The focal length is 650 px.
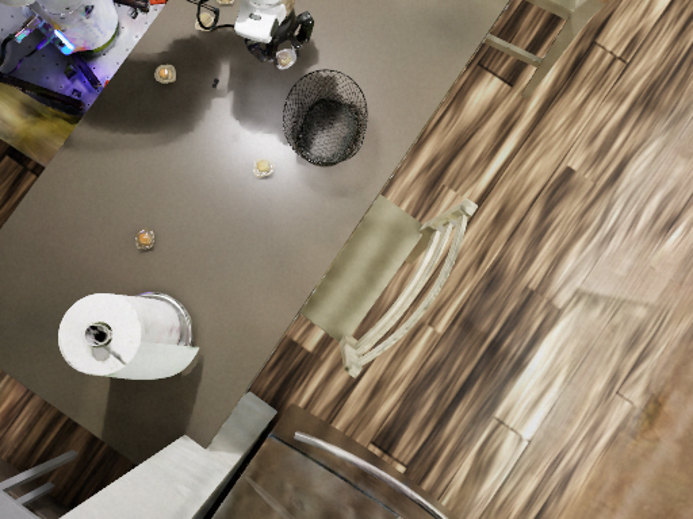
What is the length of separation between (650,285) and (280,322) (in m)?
1.535

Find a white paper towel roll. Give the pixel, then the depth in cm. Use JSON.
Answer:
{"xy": [134, 323], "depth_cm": 108.5}

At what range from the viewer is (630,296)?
230.7 cm

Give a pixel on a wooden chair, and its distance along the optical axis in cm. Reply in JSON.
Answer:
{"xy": [332, 299], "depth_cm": 168.5}

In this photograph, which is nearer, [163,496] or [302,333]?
[163,496]

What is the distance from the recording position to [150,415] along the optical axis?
1.368 metres

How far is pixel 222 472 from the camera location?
1301 millimetres

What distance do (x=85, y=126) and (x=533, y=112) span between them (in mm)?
1597

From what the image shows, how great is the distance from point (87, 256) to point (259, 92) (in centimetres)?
51.9

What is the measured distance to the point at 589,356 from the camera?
7.499ft

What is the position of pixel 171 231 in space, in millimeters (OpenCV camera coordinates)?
(-381, -60, 1407)

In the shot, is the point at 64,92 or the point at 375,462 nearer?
the point at 64,92

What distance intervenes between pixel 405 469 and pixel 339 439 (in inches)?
14.06

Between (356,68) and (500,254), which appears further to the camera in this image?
(500,254)

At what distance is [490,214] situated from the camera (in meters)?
2.337

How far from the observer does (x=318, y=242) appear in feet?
4.612

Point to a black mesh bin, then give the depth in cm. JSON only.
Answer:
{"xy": [345, 150], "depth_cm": 142.2}

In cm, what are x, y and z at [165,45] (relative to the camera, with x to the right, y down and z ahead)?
(-40.5, -48.1, 145.0)

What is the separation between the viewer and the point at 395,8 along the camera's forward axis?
4.788 feet

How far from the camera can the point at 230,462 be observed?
139.1cm
